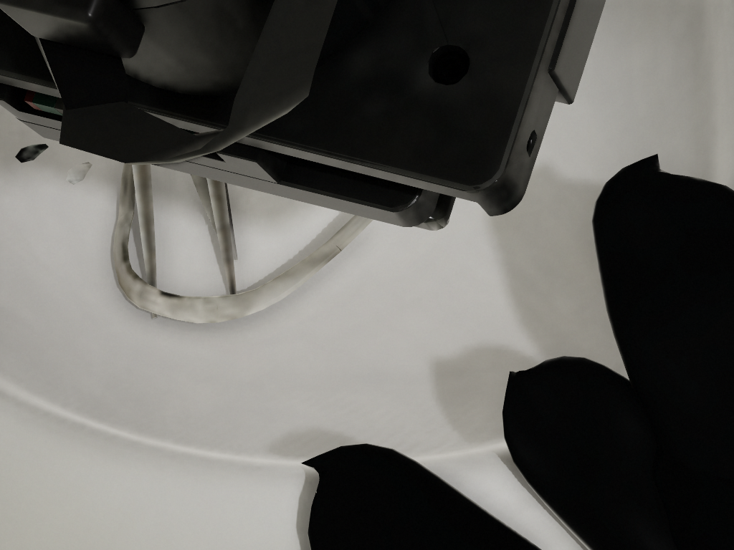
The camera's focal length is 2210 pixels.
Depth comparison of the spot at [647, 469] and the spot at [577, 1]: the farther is the spot at [647, 469].
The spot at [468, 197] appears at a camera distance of 29.8 cm.
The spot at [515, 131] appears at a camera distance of 29.5 cm.
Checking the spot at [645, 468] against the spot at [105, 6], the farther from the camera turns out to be the spot at [645, 468].
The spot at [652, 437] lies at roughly 37.0 cm from the camera.
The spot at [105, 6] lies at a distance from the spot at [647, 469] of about 14.2 cm.
